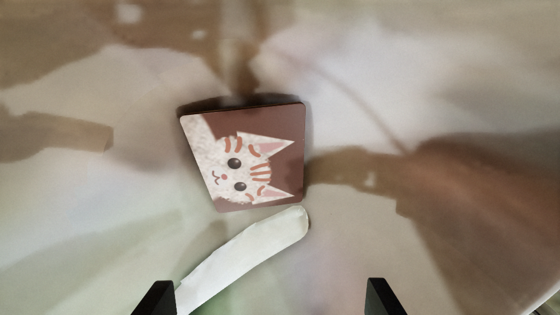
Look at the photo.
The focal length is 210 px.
Input: After going 0.11 meters forward, am I still short of the white curved strip seen at x=218, y=274?
Output: no
Input: how far to strafe and how far to raise or lower to aim at pixel x=362, y=110
(Unit: metres) Just the number. Count right and up as positive.
Output: [+0.05, +0.08]
Input: Depth of pixel x=124, y=268 from the viewer in metres? Just the number.
Output: 0.16
Input: Determine the axial distance between the fingertips and pixel x=362, y=110. (Unit: metres) Just the number.
Output: 0.04
